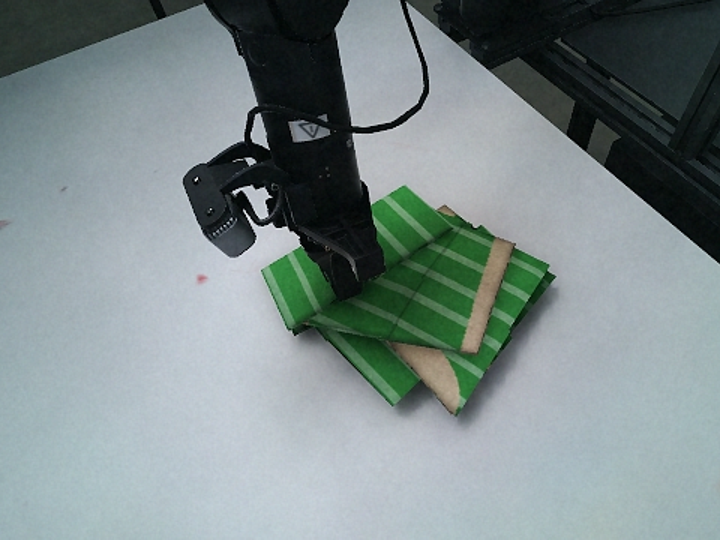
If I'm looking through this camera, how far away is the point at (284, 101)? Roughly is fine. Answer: 31 centimetres
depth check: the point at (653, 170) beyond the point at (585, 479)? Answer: yep
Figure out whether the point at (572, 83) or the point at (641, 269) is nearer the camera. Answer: the point at (641, 269)
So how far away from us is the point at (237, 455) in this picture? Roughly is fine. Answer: 41 centimetres
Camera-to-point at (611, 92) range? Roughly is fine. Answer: 61 centimetres
